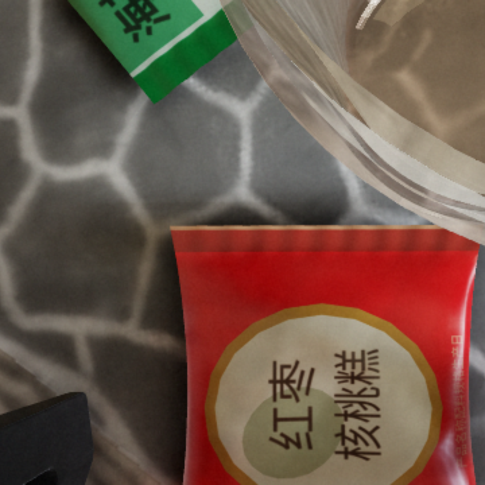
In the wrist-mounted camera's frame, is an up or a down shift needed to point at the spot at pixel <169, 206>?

up

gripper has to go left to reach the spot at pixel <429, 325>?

no

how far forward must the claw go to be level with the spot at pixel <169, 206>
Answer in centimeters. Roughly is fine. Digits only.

3

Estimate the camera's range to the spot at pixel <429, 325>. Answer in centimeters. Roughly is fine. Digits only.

11

